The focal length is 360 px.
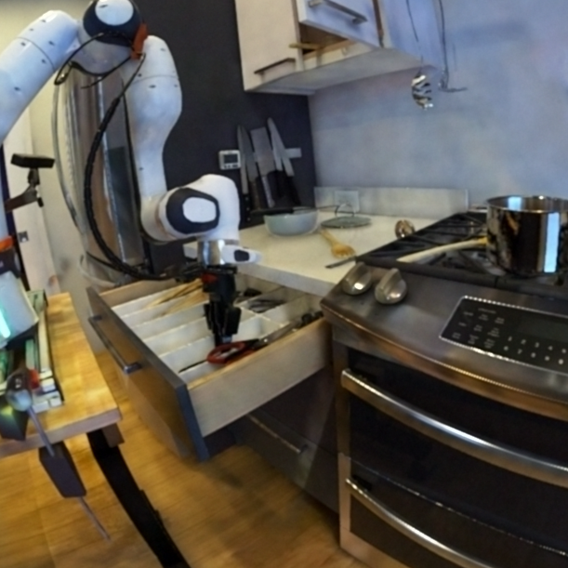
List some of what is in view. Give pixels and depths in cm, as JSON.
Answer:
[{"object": "open drawer", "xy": [165, 391], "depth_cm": 52.5}, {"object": "cast iron stove grate", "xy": [545, 291], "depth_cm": 42.2}, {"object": "cast iron stove grates", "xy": [491, 283], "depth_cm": 48.3}]

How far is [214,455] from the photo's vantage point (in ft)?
4.649

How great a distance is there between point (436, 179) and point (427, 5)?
58.2 centimetres

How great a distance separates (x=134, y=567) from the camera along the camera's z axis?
88.4 cm

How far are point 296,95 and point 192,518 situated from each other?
1.686 metres

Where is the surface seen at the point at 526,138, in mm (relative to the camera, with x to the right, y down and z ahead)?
(700, -400, 817)

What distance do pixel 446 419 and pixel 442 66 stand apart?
100.3 centimetres

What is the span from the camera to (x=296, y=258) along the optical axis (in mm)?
860

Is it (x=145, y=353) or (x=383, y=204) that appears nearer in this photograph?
(x=145, y=353)

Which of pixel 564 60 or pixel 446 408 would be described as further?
pixel 564 60

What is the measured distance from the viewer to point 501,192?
936mm

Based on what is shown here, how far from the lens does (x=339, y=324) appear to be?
0.591 m

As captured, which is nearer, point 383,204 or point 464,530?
point 464,530

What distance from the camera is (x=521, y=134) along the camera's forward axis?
82.3 centimetres

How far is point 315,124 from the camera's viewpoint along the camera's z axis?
140.4 centimetres

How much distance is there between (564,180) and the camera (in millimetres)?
772

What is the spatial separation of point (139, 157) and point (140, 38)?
24.0 centimetres

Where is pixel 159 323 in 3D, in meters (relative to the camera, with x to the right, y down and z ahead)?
(-0.315, 0.105, 0.881)
